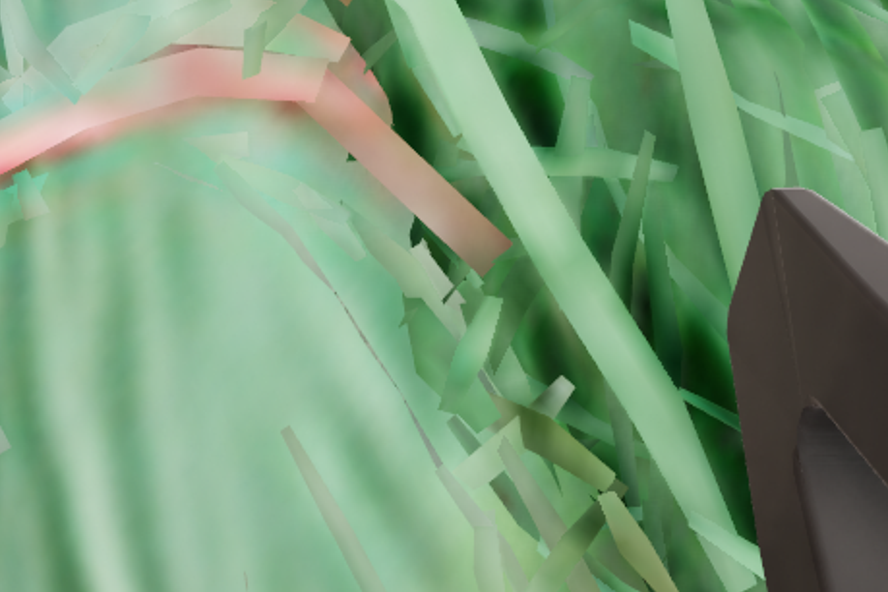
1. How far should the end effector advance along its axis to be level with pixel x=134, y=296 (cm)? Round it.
5
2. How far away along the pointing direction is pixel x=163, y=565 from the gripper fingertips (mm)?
22
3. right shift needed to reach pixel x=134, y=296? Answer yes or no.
no
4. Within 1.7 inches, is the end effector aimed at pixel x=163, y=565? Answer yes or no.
no
